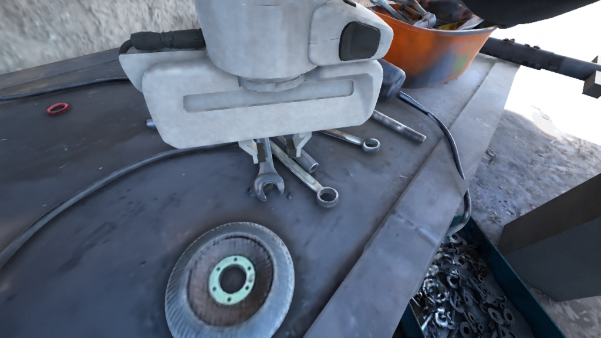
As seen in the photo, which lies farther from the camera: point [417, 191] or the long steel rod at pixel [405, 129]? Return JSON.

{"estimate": "long steel rod at pixel [405, 129]"}

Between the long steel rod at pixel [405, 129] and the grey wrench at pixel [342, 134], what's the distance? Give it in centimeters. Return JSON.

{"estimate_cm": 9.9}

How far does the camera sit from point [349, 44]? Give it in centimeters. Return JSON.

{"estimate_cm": 14.4}

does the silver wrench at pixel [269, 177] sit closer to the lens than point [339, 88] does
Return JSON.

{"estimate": false}

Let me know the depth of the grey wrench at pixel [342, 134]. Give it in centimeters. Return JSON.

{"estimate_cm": 31.1}

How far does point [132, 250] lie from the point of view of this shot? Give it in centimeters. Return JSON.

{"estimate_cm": 19.9}

